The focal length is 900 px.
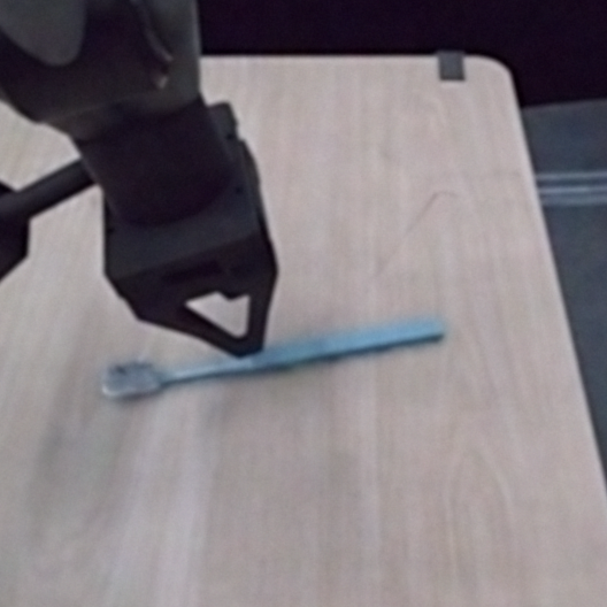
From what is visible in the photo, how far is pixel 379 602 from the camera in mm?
399

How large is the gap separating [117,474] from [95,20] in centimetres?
23.9

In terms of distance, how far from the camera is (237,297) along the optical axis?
0.497 meters

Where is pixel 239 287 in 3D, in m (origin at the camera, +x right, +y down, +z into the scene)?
(-0.027, -0.007, 0.405)

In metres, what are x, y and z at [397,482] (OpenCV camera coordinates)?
(0.047, 0.087, 0.441)

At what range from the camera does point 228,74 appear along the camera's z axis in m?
0.709

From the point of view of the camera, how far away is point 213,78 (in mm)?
705

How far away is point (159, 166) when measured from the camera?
1.216 ft

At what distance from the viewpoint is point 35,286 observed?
555mm

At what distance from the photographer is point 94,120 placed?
0.359m

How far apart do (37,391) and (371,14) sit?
117.7cm

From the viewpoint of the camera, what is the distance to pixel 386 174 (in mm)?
611
